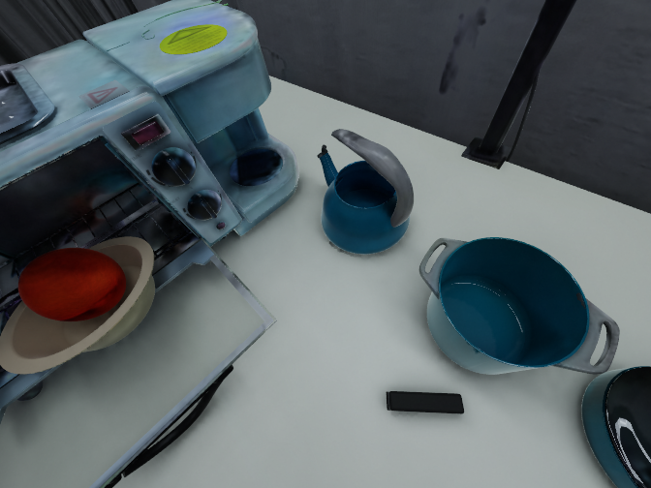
Please tell me the depth of the teal pot at (x=522, y=308) as seen from the camera.
[1] 0.27 meters
[2] 0.15 meters
1
By what amount is the point at (x=223, y=253) deeper than the small black bar at (x=418, y=399)?
[1] 0.06 meters
[2] 0.14 meters
[3] 0.09 meters
[4] 0.22 meters
2
Does the camera see the point at (x=384, y=14) from a shorter distance than the point at (x=572, y=318)?
[1] Yes
[2] No
2
the point at (x=640, y=17) vs the point at (x=361, y=355), which is further away
[1] the point at (x=361, y=355)
[2] the point at (x=640, y=17)
2
Determine whether the point at (x=339, y=224) or the point at (x=441, y=307) is closer to the camera.
[1] the point at (x=339, y=224)
[2] the point at (x=441, y=307)
2
Find the distance between the red toy tomato at (x=69, y=289) and the camera.
[1] 0.24 meters
[2] 0.37 meters
1
Please verify whether the lens is less than 0.15 meters from the blue kettle at (x=356, y=221).
[1] Yes
[2] No
2
